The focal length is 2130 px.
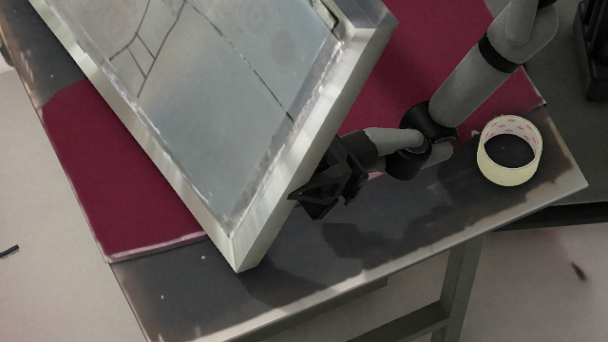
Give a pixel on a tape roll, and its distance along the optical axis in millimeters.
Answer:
(487,166), 2899 millimeters

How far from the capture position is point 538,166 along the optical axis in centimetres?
293.7

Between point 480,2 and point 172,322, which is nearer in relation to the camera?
point 172,322

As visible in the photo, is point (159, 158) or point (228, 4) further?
point (159, 158)

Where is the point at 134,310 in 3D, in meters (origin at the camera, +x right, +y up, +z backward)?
(-0.225, -0.185, -2.834)

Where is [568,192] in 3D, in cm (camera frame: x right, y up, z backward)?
(36.3, -2.9, -292.2)

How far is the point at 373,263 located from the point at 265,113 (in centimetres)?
30.3

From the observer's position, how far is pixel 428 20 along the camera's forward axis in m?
3.031

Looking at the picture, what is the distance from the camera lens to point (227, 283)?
9.360 feet

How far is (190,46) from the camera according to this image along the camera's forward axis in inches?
108.89

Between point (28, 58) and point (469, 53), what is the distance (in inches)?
25.11

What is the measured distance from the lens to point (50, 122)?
2.949m

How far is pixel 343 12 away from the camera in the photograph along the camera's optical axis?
2.535 metres

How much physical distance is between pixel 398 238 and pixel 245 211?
23.6 centimetres

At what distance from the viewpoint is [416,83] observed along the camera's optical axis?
2.987 meters

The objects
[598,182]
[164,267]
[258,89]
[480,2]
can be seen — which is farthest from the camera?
[598,182]

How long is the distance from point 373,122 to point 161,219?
32.7 cm

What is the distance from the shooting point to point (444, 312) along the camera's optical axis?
345.3cm
